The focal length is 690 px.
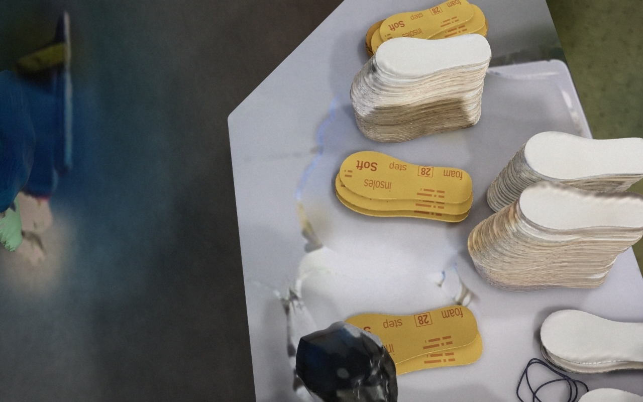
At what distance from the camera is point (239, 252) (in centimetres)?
186.9

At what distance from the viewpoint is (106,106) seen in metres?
2.058

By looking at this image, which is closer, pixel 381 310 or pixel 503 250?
pixel 503 250

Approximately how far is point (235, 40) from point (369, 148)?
3.937 feet

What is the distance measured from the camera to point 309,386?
0.784 meters

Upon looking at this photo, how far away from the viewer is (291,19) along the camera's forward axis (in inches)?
86.47

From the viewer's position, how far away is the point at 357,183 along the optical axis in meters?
1.041

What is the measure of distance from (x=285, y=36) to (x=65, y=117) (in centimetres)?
70.8

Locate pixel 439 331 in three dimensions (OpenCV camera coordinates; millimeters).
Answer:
(164, 182, 963)

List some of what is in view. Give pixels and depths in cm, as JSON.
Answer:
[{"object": "yellow sole", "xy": [370, 168], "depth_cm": 105.0}]

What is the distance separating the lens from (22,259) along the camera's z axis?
1.841m

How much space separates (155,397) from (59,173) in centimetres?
70.1

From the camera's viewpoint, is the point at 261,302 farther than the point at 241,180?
No

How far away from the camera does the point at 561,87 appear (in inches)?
44.21

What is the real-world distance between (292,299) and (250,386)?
79.6 cm

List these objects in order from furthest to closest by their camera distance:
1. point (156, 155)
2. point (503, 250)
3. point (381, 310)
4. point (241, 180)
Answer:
1. point (156, 155)
2. point (241, 180)
3. point (381, 310)
4. point (503, 250)

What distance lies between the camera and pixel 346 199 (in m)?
1.037

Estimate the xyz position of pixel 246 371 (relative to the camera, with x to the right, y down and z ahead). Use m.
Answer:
(-0.189, 0.427, 1.735)
